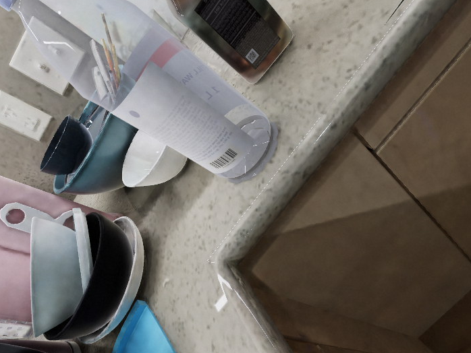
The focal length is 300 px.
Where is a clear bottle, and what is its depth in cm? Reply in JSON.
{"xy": [125, 68], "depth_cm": 21.3}
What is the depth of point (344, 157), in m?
0.329
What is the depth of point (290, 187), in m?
0.289
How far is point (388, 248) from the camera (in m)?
0.469
